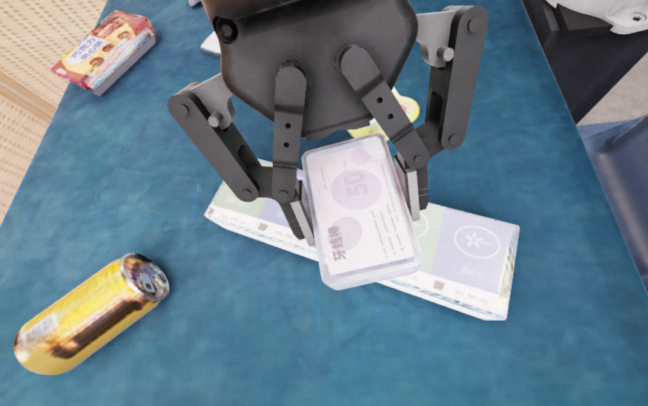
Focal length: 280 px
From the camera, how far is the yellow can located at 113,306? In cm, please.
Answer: about 25.3 centimeters
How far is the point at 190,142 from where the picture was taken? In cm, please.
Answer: about 38.3 centimeters
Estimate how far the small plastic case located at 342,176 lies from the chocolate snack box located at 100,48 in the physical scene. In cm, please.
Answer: about 48.4 centimeters
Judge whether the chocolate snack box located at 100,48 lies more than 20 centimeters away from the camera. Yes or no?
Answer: yes
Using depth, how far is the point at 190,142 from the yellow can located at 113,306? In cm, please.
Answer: about 21.6 centimeters
